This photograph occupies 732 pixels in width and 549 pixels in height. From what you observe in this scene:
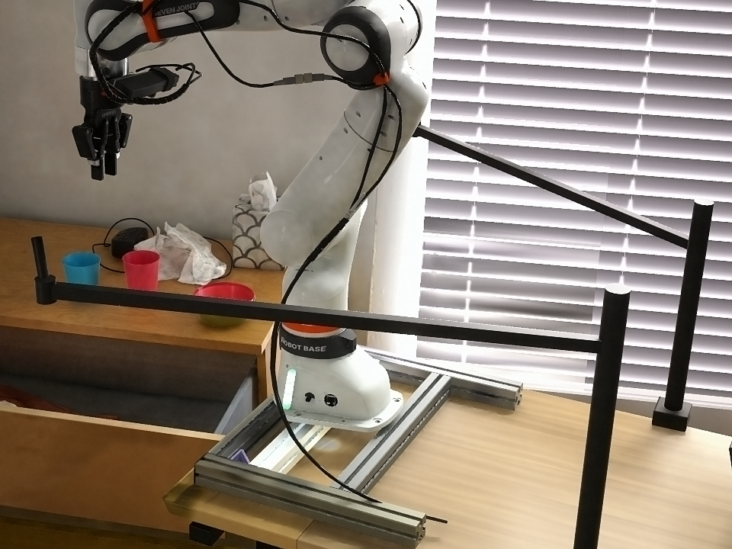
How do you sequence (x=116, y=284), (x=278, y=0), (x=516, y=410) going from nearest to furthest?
(x=278, y=0) < (x=516, y=410) < (x=116, y=284)

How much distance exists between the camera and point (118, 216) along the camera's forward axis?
298.9 cm

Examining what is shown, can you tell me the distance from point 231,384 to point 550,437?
0.749 metres

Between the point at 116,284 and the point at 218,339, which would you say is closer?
the point at 218,339

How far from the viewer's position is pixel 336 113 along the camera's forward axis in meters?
2.784

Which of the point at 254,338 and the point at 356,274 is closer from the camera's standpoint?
the point at 254,338

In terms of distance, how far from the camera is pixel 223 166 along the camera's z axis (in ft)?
9.475

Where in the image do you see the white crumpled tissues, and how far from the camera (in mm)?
[190,272], 2710 mm

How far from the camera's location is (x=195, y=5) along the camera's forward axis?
1918mm

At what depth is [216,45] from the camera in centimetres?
277.5

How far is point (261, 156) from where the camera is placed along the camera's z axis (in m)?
2.860

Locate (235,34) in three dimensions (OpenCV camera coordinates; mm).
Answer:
(-281, -516, 2757)

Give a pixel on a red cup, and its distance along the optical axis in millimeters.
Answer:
(142,271), 2575 millimeters

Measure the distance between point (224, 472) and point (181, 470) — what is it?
260mm

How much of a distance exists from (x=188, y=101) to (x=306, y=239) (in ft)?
3.193

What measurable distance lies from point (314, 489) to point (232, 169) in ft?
3.562

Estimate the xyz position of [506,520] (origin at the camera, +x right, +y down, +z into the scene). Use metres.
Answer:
(0.219, 0.382, 1.992)

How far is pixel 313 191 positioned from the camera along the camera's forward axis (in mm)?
1987

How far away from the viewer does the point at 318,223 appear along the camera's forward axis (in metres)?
1.984
